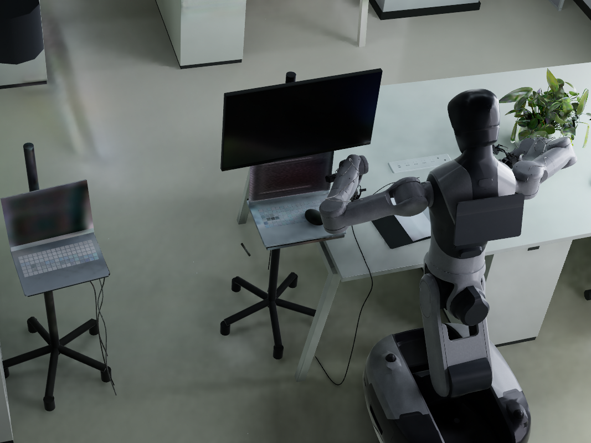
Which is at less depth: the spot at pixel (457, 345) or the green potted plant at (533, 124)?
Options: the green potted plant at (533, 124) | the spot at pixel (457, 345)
the spot at pixel (457, 345)

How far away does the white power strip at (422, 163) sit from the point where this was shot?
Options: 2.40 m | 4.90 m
4.90 m

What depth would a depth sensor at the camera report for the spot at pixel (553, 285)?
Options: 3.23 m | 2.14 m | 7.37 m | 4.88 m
4.88 m

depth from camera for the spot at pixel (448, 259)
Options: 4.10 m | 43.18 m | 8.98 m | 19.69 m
4.10 m

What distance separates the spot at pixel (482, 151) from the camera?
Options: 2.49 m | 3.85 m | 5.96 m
3.85 m

